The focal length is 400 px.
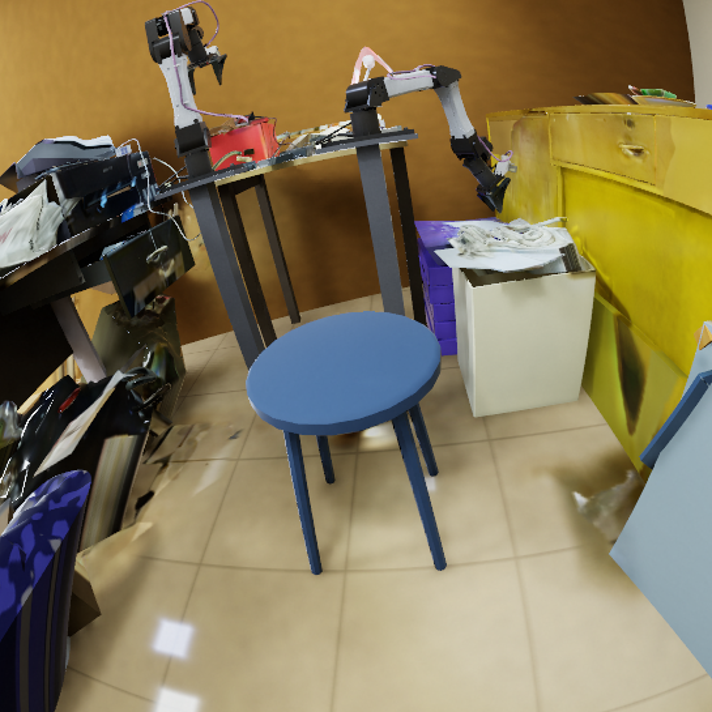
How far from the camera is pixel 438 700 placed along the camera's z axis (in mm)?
489

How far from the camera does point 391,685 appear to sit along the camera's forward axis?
1.744ft

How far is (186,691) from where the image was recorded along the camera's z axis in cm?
53.8

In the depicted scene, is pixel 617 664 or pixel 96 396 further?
pixel 96 396

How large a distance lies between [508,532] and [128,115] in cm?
206.3

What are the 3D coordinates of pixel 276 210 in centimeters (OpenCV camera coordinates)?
(-36.1, -66.3, 170.4)

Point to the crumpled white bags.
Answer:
[473,239]

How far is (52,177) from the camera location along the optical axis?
0.678m

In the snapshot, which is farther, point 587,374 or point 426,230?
point 426,230

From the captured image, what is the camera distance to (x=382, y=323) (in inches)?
27.40

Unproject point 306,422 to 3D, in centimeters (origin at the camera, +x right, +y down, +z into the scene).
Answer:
(-6.5, 8.7, 51.0)

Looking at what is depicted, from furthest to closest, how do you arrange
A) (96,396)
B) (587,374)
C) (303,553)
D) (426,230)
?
(426,230) > (587,374) > (96,396) > (303,553)

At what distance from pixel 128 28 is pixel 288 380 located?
1825 millimetres

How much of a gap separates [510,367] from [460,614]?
639 millimetres

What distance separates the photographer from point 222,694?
53.6 centimetres

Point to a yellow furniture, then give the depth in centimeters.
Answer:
(596, 148), 76.6 centimeters

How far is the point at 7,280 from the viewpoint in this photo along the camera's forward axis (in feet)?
1.788

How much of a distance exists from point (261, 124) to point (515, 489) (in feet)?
4.295

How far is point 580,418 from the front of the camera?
100.4 cm
